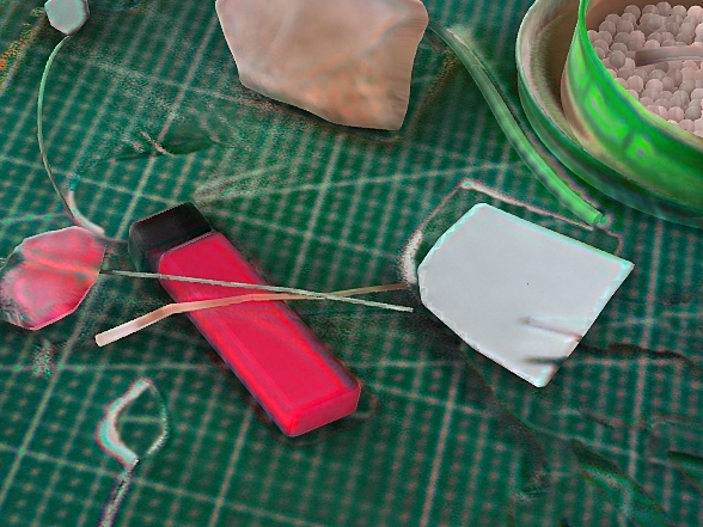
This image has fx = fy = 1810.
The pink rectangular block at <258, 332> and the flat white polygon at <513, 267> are 3.4 inches apart.
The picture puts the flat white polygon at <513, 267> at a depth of 20.5 inches.
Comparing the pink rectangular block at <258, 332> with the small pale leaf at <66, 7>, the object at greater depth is the small pale leaf.
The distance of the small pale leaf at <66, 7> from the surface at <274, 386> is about 6.6 inches.
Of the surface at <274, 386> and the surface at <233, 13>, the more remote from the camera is the surface at <233, 13>.
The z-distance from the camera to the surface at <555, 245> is 20.8 inches.
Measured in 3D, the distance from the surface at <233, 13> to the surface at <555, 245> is 4.6 inches.
